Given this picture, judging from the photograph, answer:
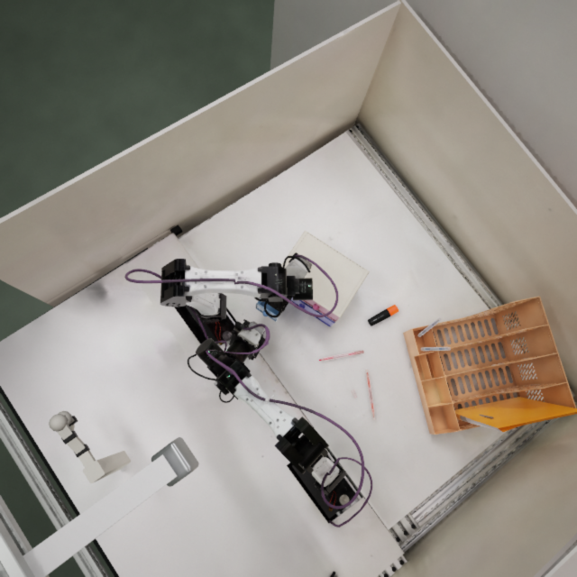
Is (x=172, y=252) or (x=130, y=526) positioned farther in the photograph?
(x=172, y=252)

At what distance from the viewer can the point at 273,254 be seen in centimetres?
167.6

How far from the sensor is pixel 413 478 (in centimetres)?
154.9

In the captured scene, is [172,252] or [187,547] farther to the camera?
[172,252]

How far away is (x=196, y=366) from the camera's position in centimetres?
157.1

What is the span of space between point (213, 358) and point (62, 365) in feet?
1.988

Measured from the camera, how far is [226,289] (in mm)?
1196

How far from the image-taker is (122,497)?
1.835ft

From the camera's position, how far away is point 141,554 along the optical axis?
144.3 cm

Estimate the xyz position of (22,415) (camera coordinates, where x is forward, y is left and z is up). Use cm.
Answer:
(150.1, 78.4, -37.4)

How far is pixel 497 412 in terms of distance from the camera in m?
1.458

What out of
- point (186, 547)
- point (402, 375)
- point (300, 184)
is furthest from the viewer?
point (300, 184)

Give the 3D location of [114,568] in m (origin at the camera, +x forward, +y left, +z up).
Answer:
(1.474, 0.505, -0.811)

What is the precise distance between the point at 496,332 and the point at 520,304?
0.185 m

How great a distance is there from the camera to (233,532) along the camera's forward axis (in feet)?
4.834

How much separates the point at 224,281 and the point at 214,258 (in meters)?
0.485

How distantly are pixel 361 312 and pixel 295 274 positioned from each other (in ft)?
1.209
